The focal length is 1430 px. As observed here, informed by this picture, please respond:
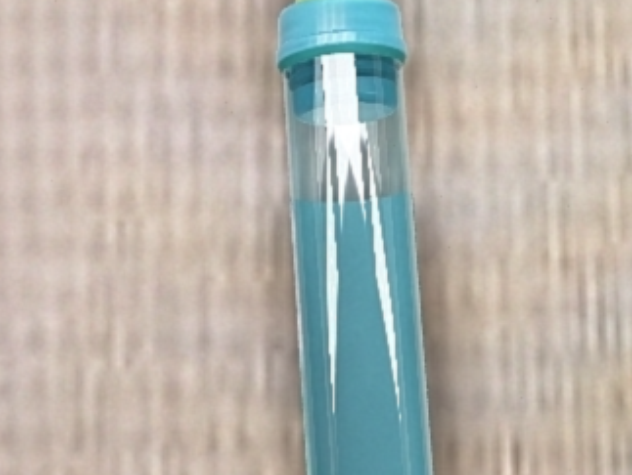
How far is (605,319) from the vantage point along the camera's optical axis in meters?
0.338

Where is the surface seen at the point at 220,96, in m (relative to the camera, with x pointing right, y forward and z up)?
(-0.023, 0.346, 0.034)

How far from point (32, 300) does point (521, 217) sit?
118mm

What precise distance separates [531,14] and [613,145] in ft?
0.124

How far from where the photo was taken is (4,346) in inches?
13.30

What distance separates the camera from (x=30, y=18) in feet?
1.147

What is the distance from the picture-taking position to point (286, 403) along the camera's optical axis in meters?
0.335

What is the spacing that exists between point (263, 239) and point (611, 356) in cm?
8.7

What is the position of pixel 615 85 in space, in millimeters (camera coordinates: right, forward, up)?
(72, 346, 37)

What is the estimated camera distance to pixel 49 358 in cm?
33.7

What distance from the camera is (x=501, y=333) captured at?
0.338m

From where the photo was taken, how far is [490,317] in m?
0.338

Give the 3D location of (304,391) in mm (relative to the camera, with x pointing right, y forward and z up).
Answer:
(-3, 314, -34)

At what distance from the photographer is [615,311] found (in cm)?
33.8

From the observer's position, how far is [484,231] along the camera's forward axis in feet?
1.119

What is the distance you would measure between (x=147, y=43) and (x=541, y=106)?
97 millimetres
